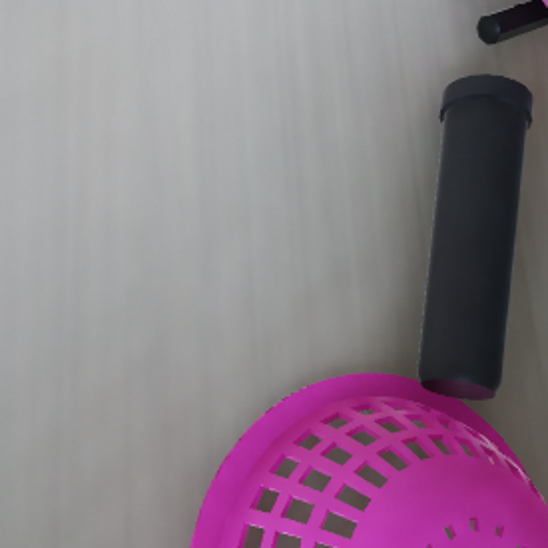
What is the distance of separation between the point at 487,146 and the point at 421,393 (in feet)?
0.17

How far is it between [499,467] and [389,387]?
0.096ft

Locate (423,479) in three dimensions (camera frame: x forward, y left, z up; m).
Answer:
(0.133, -0.023, -0.032)

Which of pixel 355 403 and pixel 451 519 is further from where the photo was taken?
pixel 355 403

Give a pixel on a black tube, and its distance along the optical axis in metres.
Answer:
(451, 345), 0.156 metres

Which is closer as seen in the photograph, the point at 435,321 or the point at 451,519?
the point at 451,519

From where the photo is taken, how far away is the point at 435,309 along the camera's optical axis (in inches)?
6.32

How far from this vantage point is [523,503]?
137 mm

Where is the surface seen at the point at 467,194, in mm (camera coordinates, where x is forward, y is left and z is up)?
(166, -39, 16)

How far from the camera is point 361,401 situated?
15.7cm

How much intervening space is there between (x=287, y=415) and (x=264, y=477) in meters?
0.01

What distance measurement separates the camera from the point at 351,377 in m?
0.16

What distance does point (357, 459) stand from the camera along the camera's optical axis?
137mm

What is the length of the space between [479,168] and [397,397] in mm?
49

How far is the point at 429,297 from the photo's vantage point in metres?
0.16

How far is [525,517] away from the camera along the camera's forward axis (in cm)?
13.6

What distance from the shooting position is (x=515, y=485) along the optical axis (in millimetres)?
139
